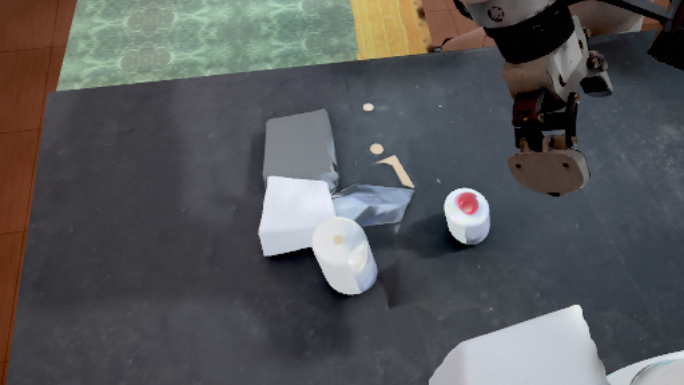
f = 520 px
Depth to point 617,68, please.
(A) 122.9 cm
(B) 285.0 cm
(C) 80.7 cm
(D) 187.1 cm
C
please estimate depth for the white angular package at 279,215
(A) 58.8 cm
(B) 38.3 cm
(C) 90.4 cm
A
Depth to the white cylinder at 357,261, please.
(A) 54.7 cm
(B) 25.0 cm
A
Need the closer of the beige scrap at 393,163 and the white roll at 460,202 to the camera.
(A) the white roll
(B) the beige scrap
A
depth check: point 645,94 vs point 78,264, which is farther
(A) point 78,264
(B) point 645,94
B
